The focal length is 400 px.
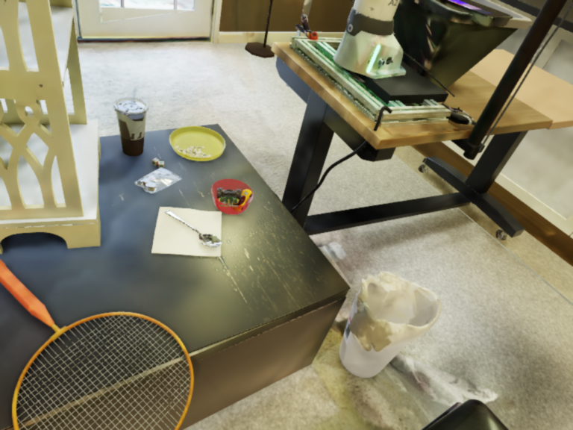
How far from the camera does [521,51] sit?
96.4 centimetres

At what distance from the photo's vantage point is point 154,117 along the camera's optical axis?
6.973 feet

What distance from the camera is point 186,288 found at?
0.92 meters

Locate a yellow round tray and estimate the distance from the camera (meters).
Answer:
(215,142), 1.370 meters

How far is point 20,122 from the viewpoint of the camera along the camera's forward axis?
1.08 m

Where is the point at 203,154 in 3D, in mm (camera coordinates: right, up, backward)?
(-268, 193, -1295)

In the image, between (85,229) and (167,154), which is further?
(167,154)

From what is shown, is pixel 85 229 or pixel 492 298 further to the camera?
pixel 492 298

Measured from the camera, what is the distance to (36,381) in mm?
710

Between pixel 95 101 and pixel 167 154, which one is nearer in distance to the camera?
pixel 167 154

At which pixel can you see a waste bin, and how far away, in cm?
(381, 318), 131.1 cm

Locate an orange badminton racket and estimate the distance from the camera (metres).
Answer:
[21,297], 0.790 metres

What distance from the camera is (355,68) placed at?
1109mm

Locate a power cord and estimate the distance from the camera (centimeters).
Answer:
[359, 148], 103.2 centimeters

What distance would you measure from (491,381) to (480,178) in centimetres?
99.5

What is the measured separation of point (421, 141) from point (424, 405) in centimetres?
84.1

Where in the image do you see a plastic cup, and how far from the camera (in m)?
[131,144], 1.191 m

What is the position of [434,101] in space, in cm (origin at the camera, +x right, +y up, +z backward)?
(41.8, 32.1, -113.6)

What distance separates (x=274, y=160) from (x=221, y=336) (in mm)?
1356

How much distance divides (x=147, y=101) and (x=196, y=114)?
27.6 cm

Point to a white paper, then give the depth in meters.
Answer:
(167, 239), 1.011 meters

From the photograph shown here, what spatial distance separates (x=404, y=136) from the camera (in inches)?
39.66

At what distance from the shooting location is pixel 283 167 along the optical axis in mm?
2061
